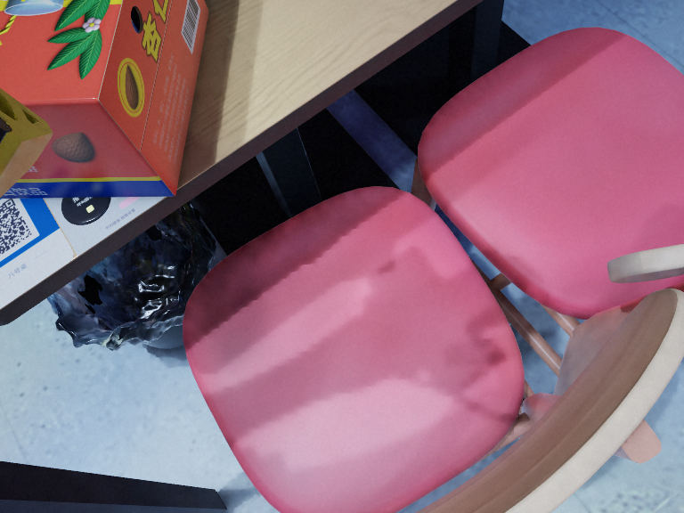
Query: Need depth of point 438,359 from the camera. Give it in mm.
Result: 758
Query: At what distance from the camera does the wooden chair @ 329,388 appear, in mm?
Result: 761
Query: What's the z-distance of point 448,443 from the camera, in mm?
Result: 722
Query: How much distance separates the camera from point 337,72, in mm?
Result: 574
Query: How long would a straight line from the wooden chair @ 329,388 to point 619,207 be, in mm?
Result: 436
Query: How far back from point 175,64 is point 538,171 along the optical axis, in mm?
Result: 293
